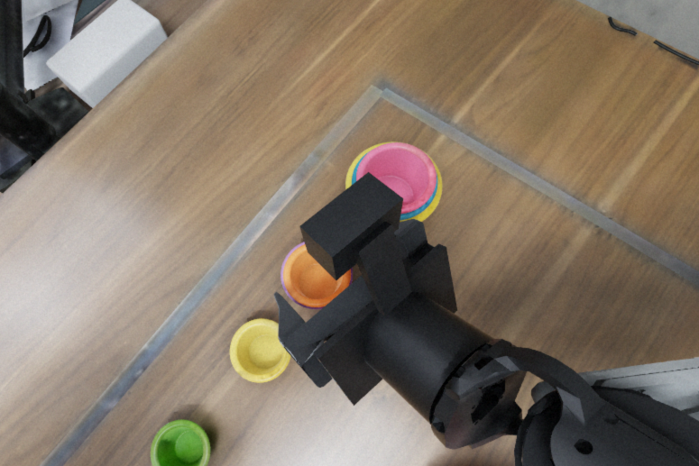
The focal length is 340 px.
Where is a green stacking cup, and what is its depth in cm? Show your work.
Position in the image: (184, 452)
Edges: (150, 452), (210, 452)
Apparent size = 210 - 150 = 60 px
Physical size: about 5.1 cm
Depth = focal length * physical size / apparent size = 340 * 5.1 / 60 = 28.9 cm
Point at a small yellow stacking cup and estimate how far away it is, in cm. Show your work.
Position in the image: (262, 359)
Edges: (247, 322), (268, 381)
Apparent size = sqrt((268 - 247)^2 + (381 - 322)^2) = 63 px
Physical size: about 5.5 cm
Depth = focal length * physical size / apparent size = 340 * 5.5 / 63 = 29.7 cm
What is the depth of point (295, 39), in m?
0.414
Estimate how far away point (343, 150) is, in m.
0.375
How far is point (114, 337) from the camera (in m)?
0.344
